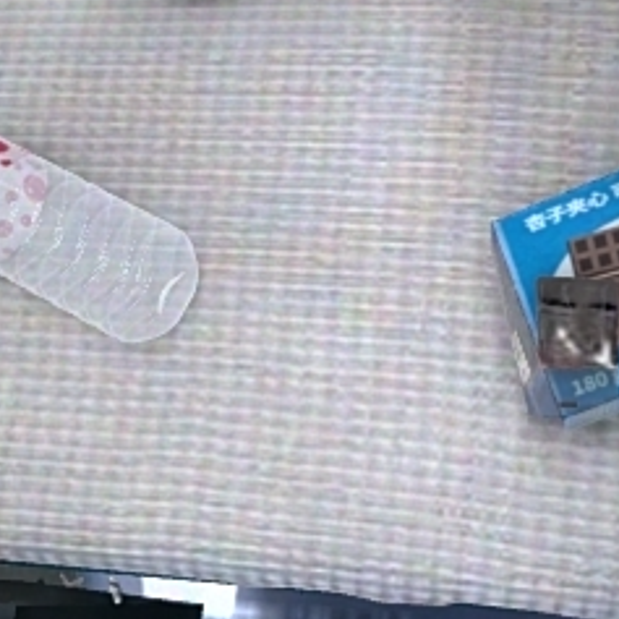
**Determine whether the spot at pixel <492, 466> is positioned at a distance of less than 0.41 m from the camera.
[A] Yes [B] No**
[B] No

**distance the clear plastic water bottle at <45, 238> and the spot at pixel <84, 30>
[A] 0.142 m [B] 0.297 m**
[A] 0.142 m

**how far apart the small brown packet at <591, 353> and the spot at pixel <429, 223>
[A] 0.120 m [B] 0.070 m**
[A] 0.120 m

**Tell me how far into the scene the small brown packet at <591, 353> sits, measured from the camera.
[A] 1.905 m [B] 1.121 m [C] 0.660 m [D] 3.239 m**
[C] 0.660 m

